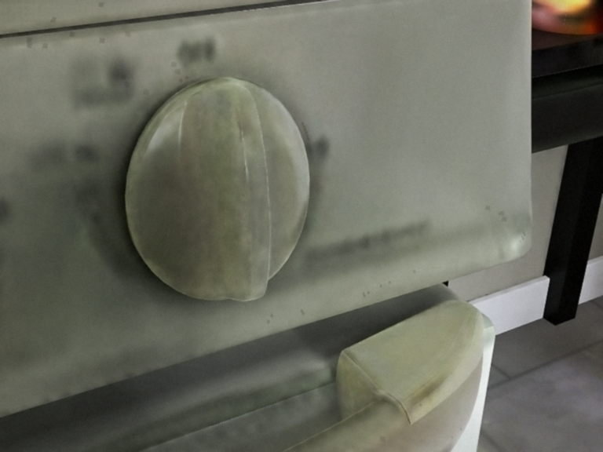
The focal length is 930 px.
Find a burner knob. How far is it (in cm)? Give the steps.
Position in the image: (196, 195)
Opposite edges: (212, 299), (222, 77)
Size in the image = √((222 - 212)² + (299 - 77)²) = 222 px
Actual size ≈ 5.7 cm
Depth = focal length × actual size / size in the image = 930 × 5.7 / 222 = 23.9 cm
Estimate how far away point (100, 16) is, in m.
0.218
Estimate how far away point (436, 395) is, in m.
0.270
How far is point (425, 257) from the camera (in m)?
0.287
